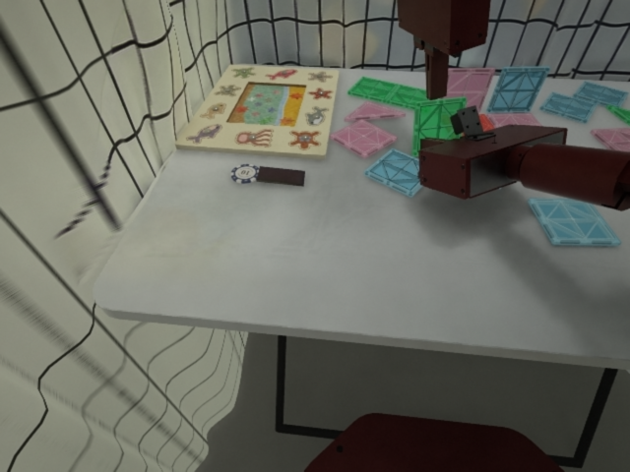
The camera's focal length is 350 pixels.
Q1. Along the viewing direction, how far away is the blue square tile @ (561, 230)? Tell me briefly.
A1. I'd say 40.4 centimetres.

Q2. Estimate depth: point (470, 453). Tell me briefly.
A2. The depth is 69.2 centimetres.

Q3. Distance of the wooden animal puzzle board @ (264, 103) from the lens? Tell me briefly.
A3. I'd estimate 61.4 centimetres.

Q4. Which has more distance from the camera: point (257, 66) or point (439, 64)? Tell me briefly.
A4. Point (257, 66), it's more distant.

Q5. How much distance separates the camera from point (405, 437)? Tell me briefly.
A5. About 71.1 centimetres.

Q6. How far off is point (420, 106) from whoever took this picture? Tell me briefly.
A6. 47.8 centimetres, roughly.

